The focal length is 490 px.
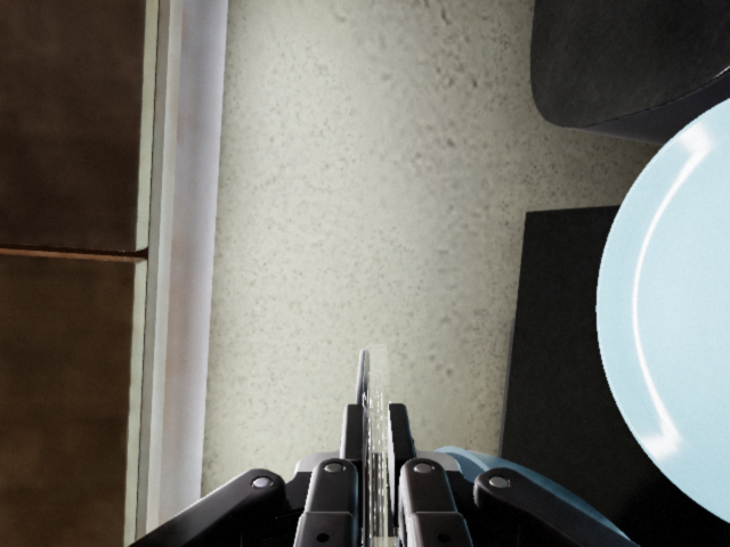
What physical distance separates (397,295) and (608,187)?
28.0 centimetres

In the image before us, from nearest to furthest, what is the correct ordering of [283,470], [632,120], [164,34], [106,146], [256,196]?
[106,146] < [164,34] < [632,120] < [256,196] < [283,470]

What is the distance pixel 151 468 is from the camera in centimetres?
39.7

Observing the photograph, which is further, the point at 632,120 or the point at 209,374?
the point at 209,374

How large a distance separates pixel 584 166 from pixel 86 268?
21.19 inches

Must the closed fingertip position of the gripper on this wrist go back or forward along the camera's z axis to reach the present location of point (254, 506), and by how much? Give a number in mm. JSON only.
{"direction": "back", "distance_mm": 59}

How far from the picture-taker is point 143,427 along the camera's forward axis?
8.26 inches

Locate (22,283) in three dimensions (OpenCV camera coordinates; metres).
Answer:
(-0.119, 0.003, 0.171)

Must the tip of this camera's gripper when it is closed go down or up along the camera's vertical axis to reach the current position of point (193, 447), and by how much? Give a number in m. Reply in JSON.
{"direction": "down", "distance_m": 0.124}

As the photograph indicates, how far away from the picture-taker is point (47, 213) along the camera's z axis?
0.558ft

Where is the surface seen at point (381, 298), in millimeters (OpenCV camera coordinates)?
(18, 27, 533)

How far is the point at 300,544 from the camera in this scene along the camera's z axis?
0.320ft

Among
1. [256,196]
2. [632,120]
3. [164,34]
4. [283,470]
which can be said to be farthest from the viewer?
[283,470]

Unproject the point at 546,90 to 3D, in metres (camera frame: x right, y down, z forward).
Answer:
(0.162, -0.163, 0.439)

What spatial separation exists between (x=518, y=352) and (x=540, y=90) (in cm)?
25.4

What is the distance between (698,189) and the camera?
0.298 m

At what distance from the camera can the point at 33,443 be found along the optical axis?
17.7cm

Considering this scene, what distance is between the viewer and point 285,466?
532 millimetres

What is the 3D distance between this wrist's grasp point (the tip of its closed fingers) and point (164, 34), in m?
0.178

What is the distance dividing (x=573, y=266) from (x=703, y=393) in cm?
15.9

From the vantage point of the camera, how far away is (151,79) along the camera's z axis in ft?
0.602

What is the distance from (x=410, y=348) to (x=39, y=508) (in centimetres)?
40.3

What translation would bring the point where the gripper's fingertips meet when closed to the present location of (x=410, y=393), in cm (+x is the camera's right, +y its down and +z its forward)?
(4.7, 7.9, 37.7)

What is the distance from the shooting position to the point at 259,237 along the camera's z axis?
500mm

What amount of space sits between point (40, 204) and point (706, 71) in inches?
13.79

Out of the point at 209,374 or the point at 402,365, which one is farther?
the point at 402,365
